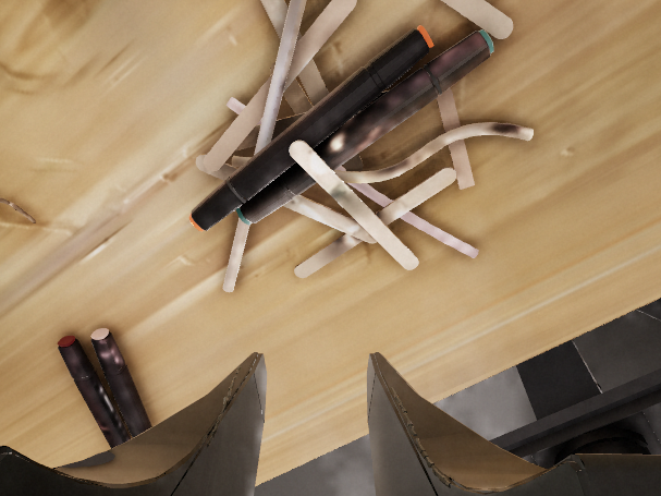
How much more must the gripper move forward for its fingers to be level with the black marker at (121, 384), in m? Around 0.117 m.
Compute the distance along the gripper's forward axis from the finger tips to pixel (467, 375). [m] Around 0.124 m.
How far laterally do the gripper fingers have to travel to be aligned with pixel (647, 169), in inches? Right by 7.0 in.
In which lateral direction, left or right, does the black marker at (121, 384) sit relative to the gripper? Left.
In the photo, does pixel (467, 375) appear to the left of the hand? No.
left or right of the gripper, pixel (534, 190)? Right.
